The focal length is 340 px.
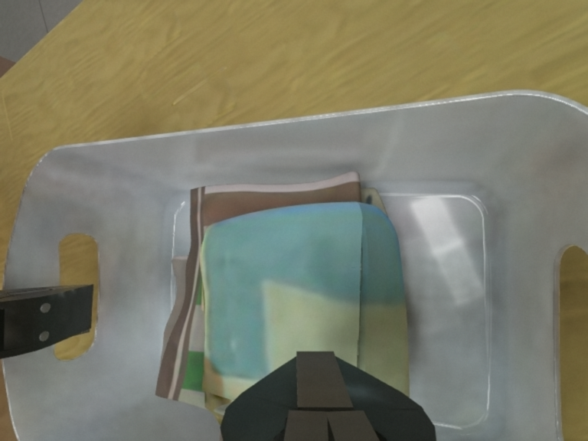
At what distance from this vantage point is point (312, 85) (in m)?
0.270

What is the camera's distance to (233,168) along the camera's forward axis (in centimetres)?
22.9

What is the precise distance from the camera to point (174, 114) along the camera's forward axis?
32.2 centimetres

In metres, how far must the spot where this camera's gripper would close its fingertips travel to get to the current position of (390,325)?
0.088

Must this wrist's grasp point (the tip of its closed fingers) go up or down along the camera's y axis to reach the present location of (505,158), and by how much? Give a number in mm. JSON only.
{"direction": "up", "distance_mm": 87}

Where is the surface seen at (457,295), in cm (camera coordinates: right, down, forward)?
(10.8, 5.0, 22.2)

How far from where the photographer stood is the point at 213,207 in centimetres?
23.8

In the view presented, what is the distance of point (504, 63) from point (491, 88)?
0.67 inches

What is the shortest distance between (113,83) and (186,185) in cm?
16.8

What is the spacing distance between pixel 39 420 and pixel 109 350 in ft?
0.187

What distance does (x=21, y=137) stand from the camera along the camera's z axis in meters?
0.412

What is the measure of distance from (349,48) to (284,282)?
19.1cm

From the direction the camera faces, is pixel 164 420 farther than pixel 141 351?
No

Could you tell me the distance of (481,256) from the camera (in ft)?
0.714

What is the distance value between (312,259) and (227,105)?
0.617 ft

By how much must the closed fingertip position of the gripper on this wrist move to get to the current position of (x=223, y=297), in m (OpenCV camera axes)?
(-0.048, -0.011, 0.088)

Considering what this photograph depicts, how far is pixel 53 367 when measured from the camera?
0.230m

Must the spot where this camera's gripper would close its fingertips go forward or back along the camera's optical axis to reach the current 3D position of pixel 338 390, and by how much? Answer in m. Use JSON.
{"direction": "back", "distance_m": 0.026}

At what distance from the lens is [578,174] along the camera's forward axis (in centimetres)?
12.8

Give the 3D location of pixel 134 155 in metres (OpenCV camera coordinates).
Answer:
(-0.101, -0.041, 0.211)

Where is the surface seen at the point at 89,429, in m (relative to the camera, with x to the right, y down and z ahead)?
(-0.142, 0.146, 0.233)

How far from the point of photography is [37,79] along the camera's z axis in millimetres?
404

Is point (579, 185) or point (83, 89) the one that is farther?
point (83, 89)

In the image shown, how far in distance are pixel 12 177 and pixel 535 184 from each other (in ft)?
1.740

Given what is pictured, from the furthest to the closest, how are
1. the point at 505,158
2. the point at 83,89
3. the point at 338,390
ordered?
the point at 83,89 → the point at 505,158 → the point at 338,390

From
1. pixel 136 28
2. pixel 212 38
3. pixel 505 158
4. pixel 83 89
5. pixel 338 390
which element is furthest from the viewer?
pixel 83 89

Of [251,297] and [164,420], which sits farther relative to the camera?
[164,420]
